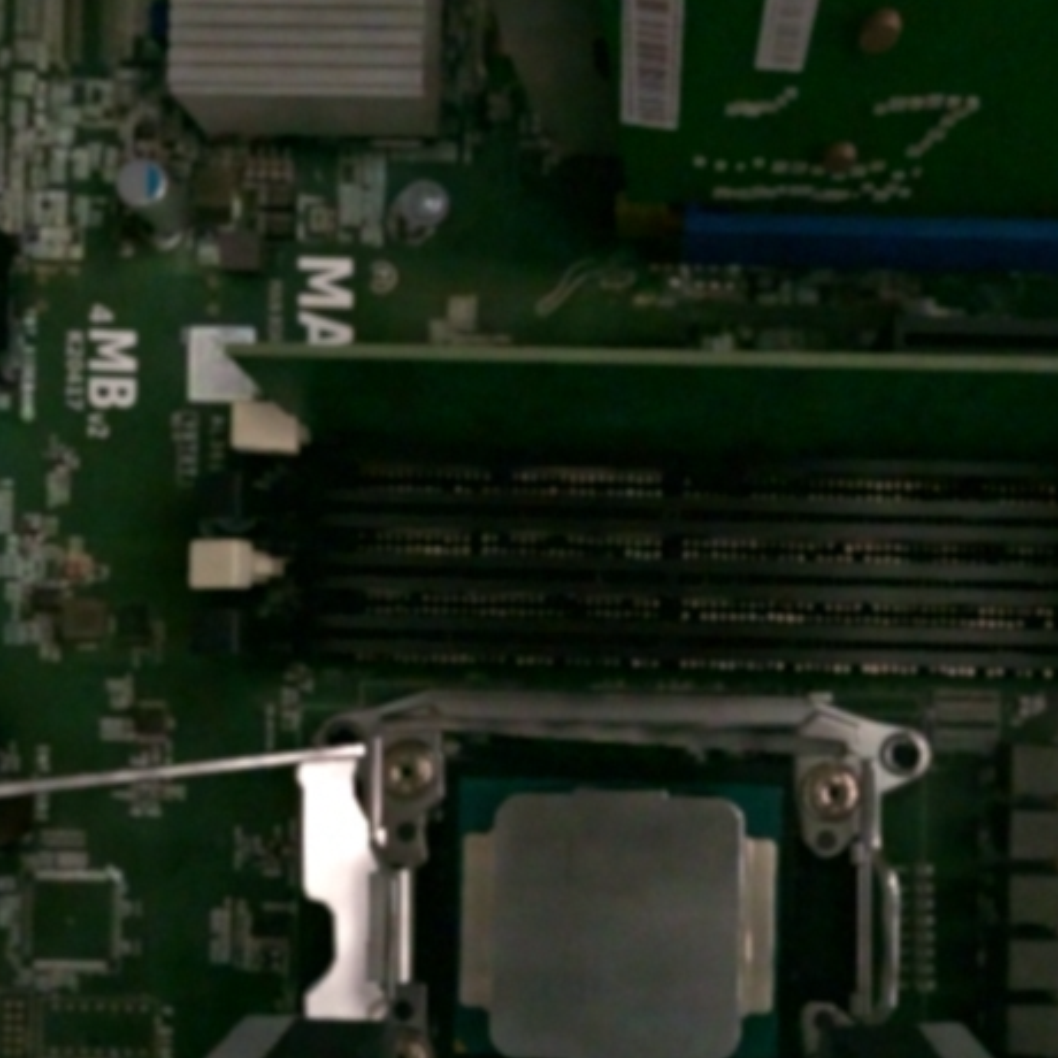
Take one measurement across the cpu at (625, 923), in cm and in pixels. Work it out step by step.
Real size ≈ 5.2 cm
Opposite edges: (458, 919), (777, 927)
Apparent size = √((777 - 458)² + (927 - 919)²) = 319 px
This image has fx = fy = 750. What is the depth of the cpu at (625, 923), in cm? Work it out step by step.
Depth = focal length × real size / apparent size = 750 × 5.2 / 319 = 12.2 cm
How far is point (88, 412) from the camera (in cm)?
13.1
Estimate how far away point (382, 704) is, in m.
0.129
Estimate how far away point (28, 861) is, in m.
0.129
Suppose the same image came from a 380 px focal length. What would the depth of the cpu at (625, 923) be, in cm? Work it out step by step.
Depth = focal length × real size / apparent size = 380 × 5.2 / 319 = 6.2 cm
